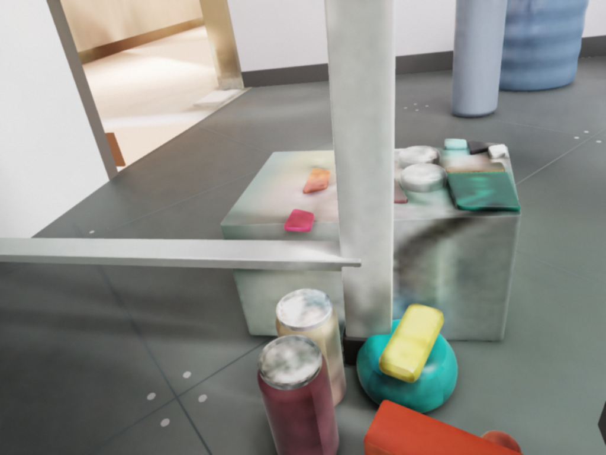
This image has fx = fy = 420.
| 3D distance between point (232, 119) and the can seen at (295, 361) | 49.1 inches |
| estimated 3D distance, point (377, 332) to the light blue-grey cylinder seen at (482, 26) | 35.7 inches |
| depth reading for the can seen at (295, 361) | 14.2 inches |
| real distance point (92, 118) to point (545, 50) | 49.5 inches |
